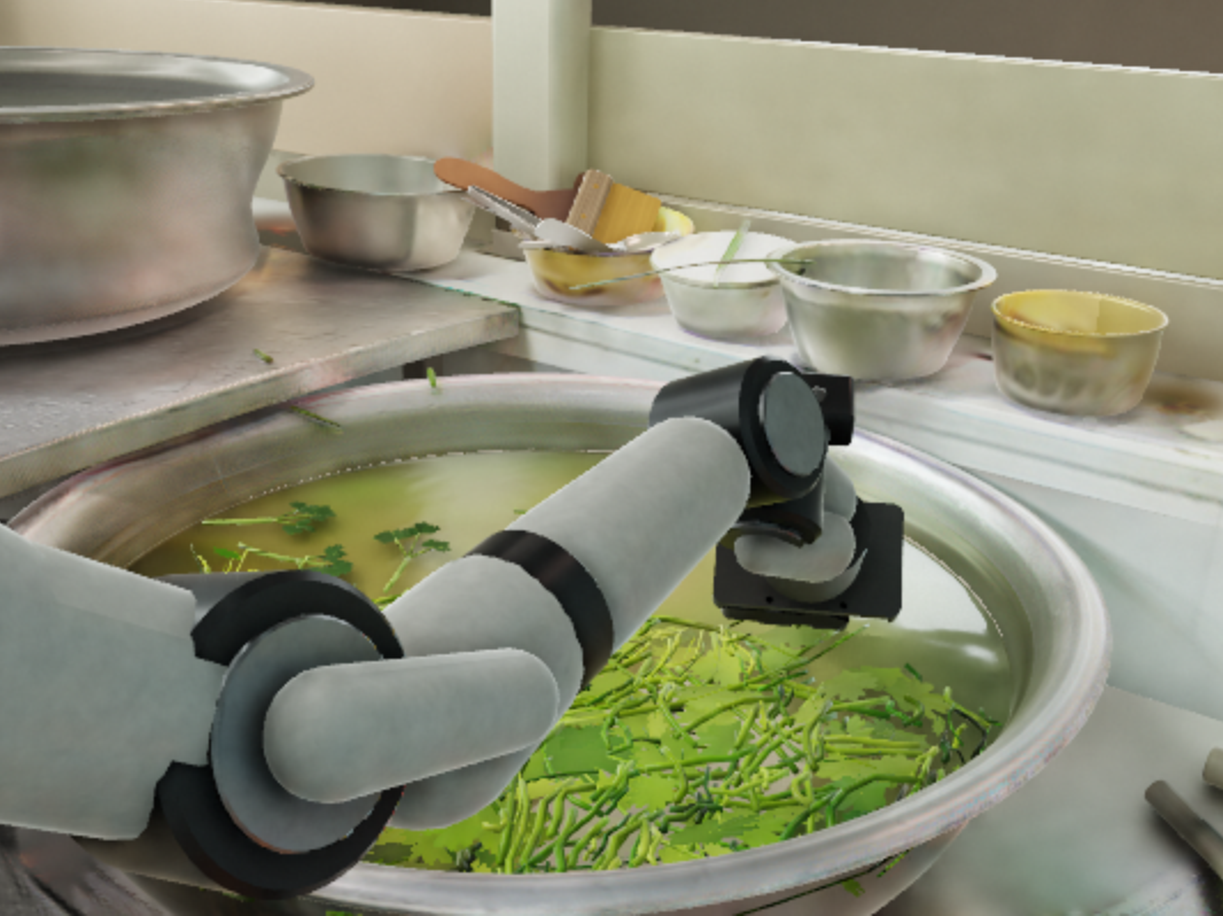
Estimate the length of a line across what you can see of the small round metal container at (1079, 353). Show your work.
Real size ≈ 11.6 cm
Opposite edges: (991, 347), (1155, 359)
Size in the image = √((1155 − 991)² + (359 − 347)²) = 164 px
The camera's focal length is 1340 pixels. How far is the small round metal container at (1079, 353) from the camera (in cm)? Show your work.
Depth = focal length × real size ÷ size in the image = 1340 × 11.6 ÷ 164 = 94.8 cm
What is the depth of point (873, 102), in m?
1.188
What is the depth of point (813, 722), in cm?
72.2
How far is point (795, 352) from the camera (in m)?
1.124
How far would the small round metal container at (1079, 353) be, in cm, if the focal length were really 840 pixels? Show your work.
Depth = focal length × real size ÷ size in the image = 840 × 11.6 ÷ 164 = 59.4 cm
